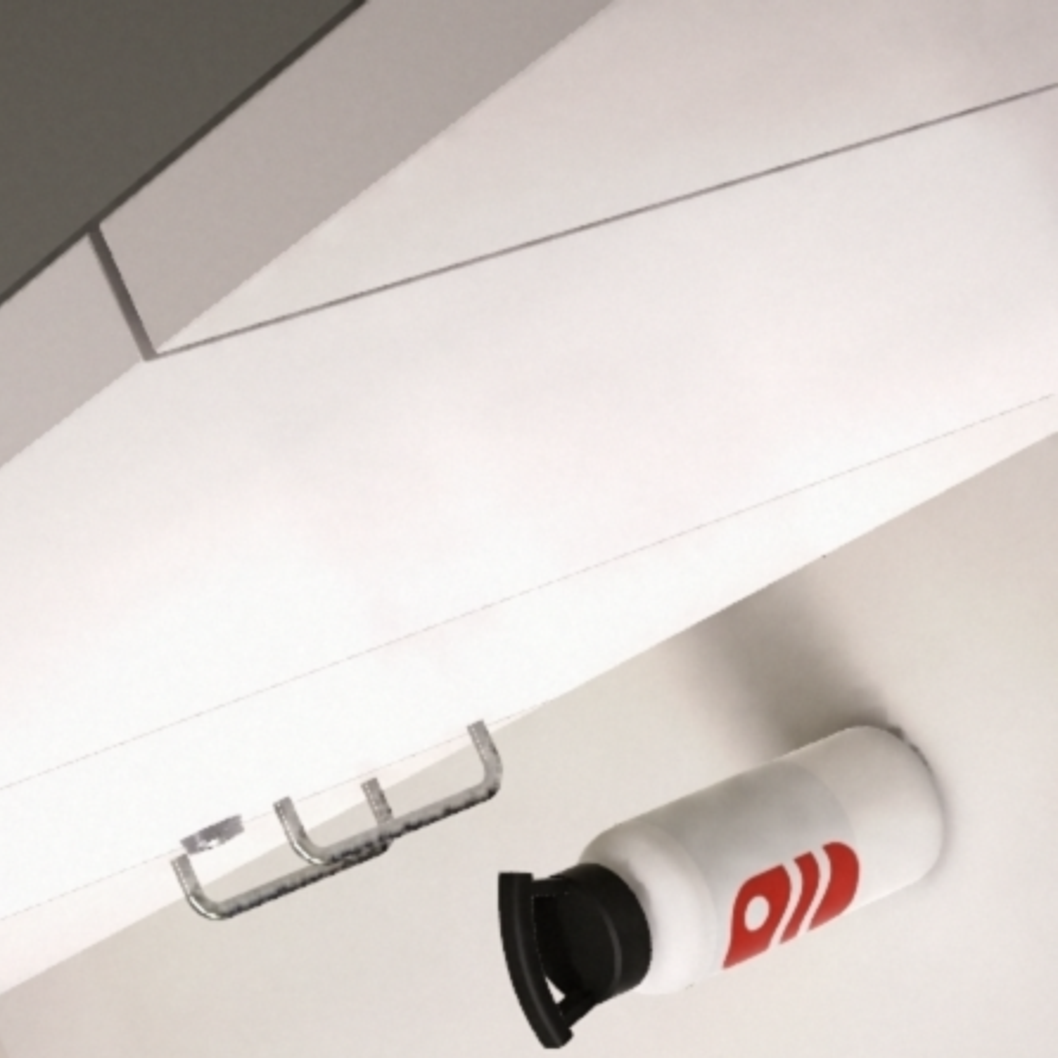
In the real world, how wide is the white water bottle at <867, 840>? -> About 0.09 metres.
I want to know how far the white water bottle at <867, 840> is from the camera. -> The white water bottle at <867, 840> sits about 2.11 metres away.
